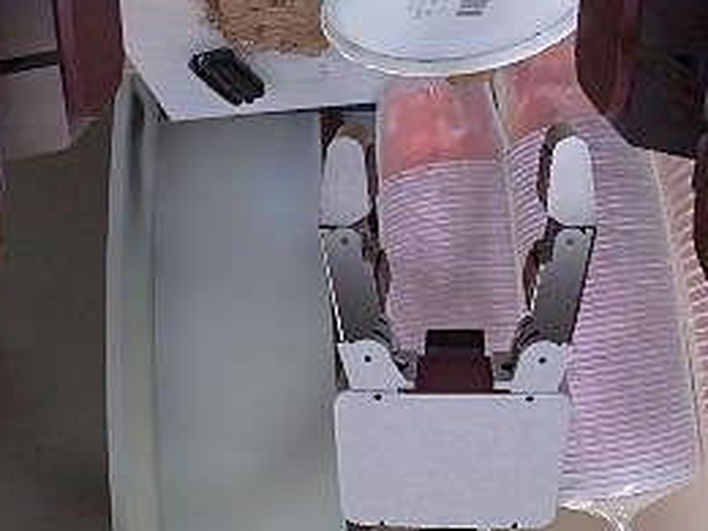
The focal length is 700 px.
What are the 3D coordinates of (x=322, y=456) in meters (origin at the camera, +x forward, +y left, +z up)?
(1.894, 0.085, -0.529)

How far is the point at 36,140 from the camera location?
11.1 cm

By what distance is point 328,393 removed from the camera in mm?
1927

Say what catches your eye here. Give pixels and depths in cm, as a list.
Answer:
- black case (230, 80): 75.4 cm

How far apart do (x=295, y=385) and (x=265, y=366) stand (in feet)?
0.32

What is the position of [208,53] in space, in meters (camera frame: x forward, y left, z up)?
(0.718, 0.159, 0.226)

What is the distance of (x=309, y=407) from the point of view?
1.92 metres

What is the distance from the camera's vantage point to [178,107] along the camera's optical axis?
0.86 m

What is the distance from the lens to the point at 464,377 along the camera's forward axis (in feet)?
1.47

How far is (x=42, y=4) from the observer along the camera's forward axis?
100 millimetres

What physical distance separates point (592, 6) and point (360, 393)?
350mm

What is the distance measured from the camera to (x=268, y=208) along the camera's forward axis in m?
2.04

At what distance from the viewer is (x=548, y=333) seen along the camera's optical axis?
1.350ft
